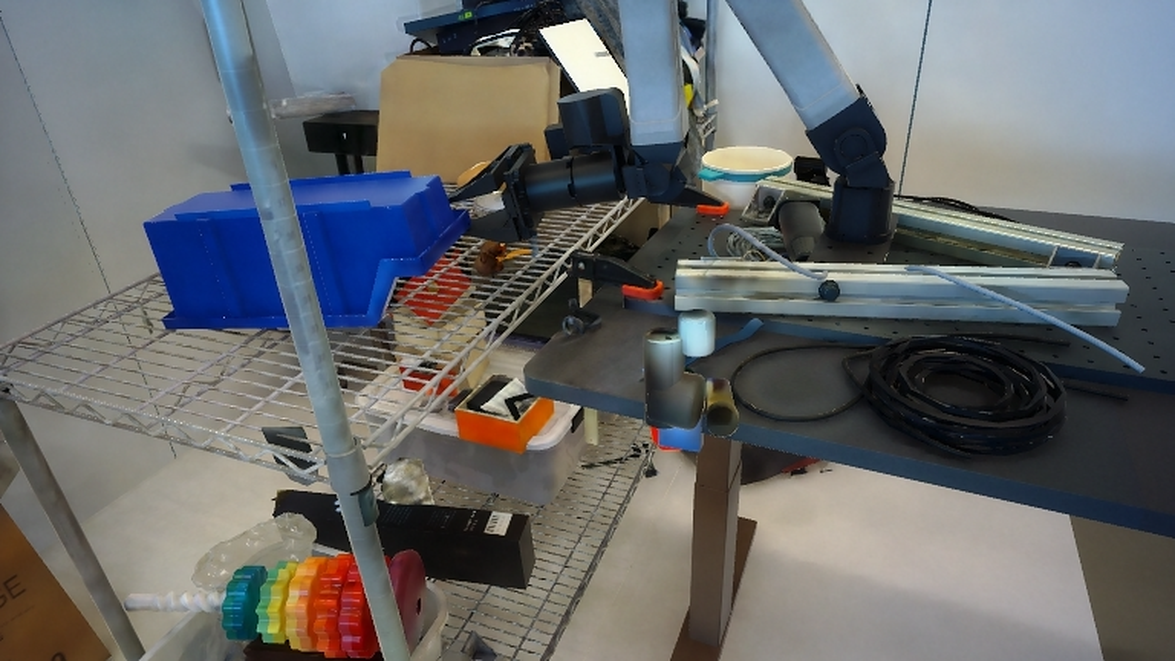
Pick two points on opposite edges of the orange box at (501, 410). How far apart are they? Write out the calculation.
True size ≈ 16.0 cm
Opposite edges: (462, 401), (546, 422)
Size in pixels = √((546 - 462)² + (422 - 401)²) = 87 px
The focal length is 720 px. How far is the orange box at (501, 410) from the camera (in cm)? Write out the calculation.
Depth = focal length · true size / size in pixels = 720 · 16.0 / 87 = 132.4 cm
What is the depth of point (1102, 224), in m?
0.908
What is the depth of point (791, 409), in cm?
59.0
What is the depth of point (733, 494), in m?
1.046
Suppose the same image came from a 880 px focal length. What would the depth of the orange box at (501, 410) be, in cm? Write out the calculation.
Depth = focal length · true size / size in pixels = 880 · 16.0 / 87 = 161.8 cm
